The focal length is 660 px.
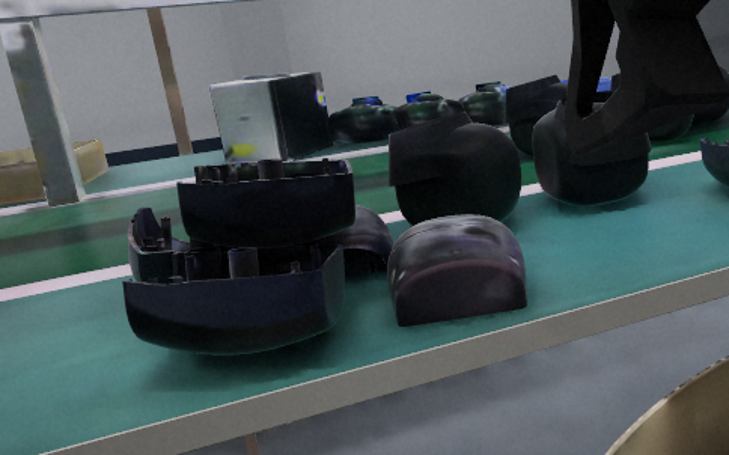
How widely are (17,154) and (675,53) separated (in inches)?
53.63

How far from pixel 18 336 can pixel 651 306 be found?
0.49 metres

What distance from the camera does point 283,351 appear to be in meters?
0.47

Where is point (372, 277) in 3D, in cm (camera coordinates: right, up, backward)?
(1.2, -4.2, -57.6)

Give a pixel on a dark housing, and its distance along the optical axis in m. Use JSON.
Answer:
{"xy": [467, 270], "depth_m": 0.456}

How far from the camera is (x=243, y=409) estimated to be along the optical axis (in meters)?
0.42

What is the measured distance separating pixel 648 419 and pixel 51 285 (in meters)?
0.56

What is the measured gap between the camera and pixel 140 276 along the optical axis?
54.4 centimetres

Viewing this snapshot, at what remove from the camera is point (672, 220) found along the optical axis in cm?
57.6

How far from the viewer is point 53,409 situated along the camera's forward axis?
46.3 centimetres

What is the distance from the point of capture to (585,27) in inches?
7.05

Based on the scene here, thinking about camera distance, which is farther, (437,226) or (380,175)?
(380,175)

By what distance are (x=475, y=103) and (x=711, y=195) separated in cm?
61.4

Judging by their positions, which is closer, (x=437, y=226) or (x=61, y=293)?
(x=437, y=226)

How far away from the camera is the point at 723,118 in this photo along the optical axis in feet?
3.30

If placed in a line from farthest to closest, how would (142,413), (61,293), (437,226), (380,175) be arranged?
(380,175) → (61,293) → (437,226) → (142,413)

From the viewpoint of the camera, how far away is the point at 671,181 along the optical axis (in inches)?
27.42

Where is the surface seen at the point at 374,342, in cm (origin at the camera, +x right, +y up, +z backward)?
(1.1, -7.7, -46.0)
